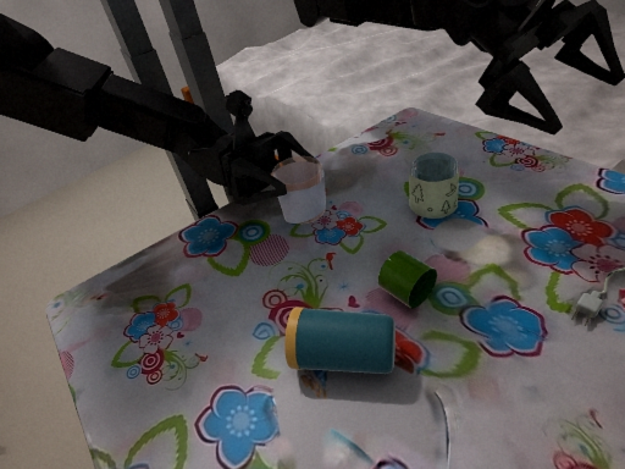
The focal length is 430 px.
(1) Identify whichever of the power plug located at x=593, y=302 and the glass cup located at x=427, y=191 lies farther from the camera.
Solution: The glass cup is further.
(2) Estimate how far from the lens the green cup located at x=413, y=291 is. (in millimetres)
Solution: Looks like 518 millimeters.
(3) Check whether the white cup located at x=310, y=202 lies at a greater depth than the teal cup located at x=336, y=346. Reply YES or NO.
Solution: YES
(4) How far does the camera sit from point x=538, y=122? (in millimetres)
Solution: Maybe 449 millimeters.
(5) Need the farther of point x=585, y=108 and point x=462, y=86 from the camera.
Solution: Point x=462, y=86.
